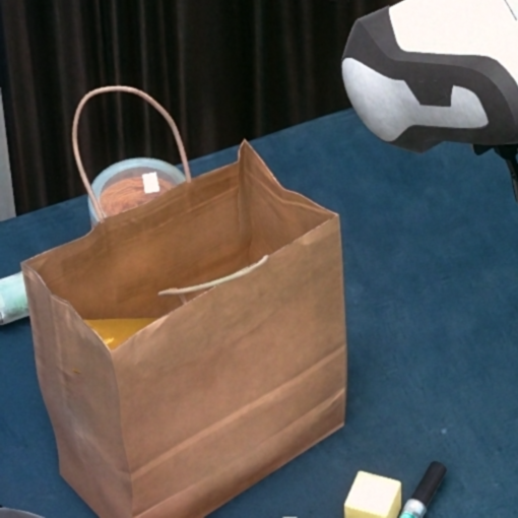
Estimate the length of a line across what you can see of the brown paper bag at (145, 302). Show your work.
Real size ~ 23.9 cm
Opposite edges: (28, 308), (344, 292)
Size in pixels = sqrt((344 - 28)**2 + (308 - 292)**2) = 316 px
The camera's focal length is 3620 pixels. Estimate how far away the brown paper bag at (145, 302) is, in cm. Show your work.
Depth = focal length * real size / size in pixels = 3620 * 23.9 / 316 = 273.8 cm
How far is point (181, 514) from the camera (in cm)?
276.9
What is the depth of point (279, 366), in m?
2.735
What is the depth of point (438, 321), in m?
2.928
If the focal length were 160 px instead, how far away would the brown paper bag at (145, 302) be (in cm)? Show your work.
Depth = focal length * real size / size in pixels = 160 * 23.9 / 316 = 12.1 cm
